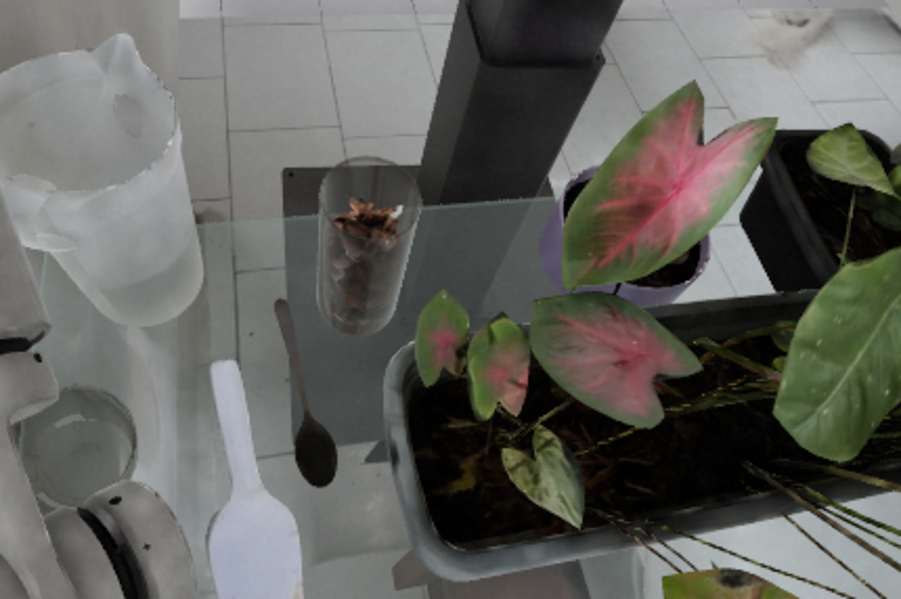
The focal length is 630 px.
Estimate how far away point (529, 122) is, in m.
0.727
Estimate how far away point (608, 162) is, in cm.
37.3
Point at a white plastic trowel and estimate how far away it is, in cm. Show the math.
Pixel: (242, 562)
Edges: (205, 544), (298, 534)
Span in the image = sqrt((298 - 205)^2 + (544 - 534)^2) = 94 px
Physical span ≈ 7.2 cm
Distance = focal length * physical span / span in the image = 630 * 7.2 / 94 = 48.3 cm
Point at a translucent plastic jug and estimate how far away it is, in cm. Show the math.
Pixel: (116, 158)
Edges: (54, 54), (154, 324)
Span in the image = sqrt((154 - 54)^2 + (324 - 54)^2) = 288 px
Physical span ≈ 23.9 cm
Distance = focal length * physical span / span in the image = 630 * 23.9 / 288 = 52.3 cm
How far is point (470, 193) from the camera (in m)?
0.833
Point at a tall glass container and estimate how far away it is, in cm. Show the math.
Pixel: (346, 285)
Edges: (318, 244), (410, 246)
Span in the image = sqrt((410 - 318)^2 + (246 - 244)^2) = 92 px
Physical span ≈ 7.5 cm
Distance = focal length * physical span / span in the image = 630 * 7.5 / 92 = 51.4 cm
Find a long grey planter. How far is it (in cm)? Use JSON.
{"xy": [824, 375], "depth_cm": 29.7}
